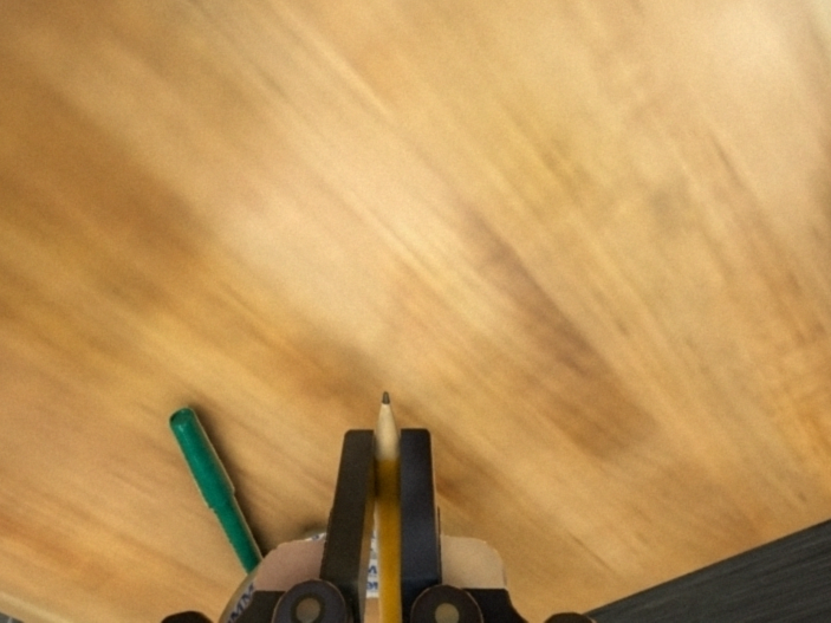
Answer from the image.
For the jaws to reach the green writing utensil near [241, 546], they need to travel fifty-six millimetres to the left, seventy-nine millimetres down and twenty-seven millimetres forward.
